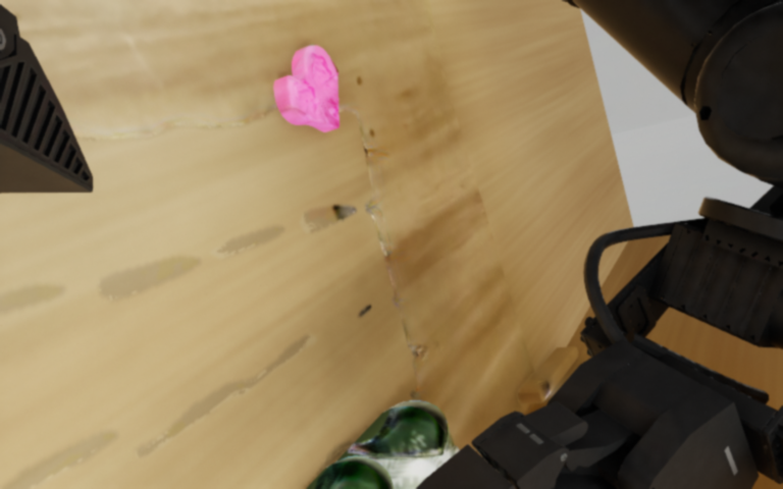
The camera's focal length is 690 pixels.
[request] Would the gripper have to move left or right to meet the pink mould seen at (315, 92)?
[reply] Right.
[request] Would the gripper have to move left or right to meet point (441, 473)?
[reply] Right.
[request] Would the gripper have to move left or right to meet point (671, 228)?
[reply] Right.
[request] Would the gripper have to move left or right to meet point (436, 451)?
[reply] Right.
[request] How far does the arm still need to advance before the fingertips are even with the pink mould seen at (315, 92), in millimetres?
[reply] The pink mould seen at (315, 92) is 240 mm ahead.
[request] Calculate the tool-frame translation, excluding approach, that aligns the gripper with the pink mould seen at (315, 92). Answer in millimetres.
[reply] To center the pink mould seen at (315, 92) on the tool axis, the gripper moves 47 mm right and 167 mm up.
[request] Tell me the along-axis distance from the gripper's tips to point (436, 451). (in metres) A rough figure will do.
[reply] Around 0.26 m forward.
